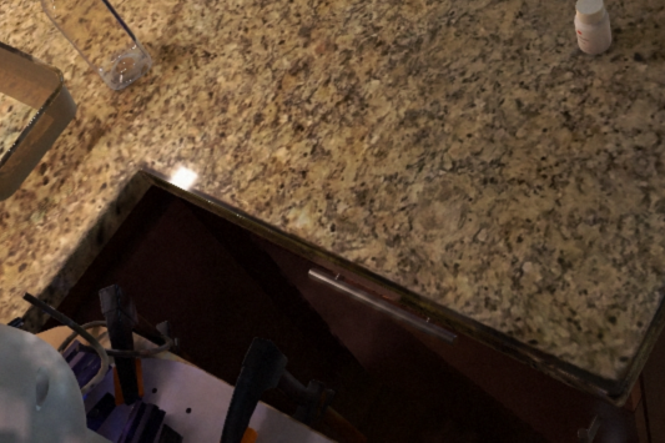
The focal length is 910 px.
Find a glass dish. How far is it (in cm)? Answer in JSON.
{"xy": [45, 80], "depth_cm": 108.9}
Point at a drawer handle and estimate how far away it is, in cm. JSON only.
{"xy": [341, 286], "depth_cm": 99.4}
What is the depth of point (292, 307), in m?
1.432
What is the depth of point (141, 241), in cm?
107.5
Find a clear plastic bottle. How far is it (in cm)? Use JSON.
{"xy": [109, 49], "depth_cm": 102.6}
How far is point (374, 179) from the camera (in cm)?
91.1
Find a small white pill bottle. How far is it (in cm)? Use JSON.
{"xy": [598, 41], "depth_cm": 89.9}
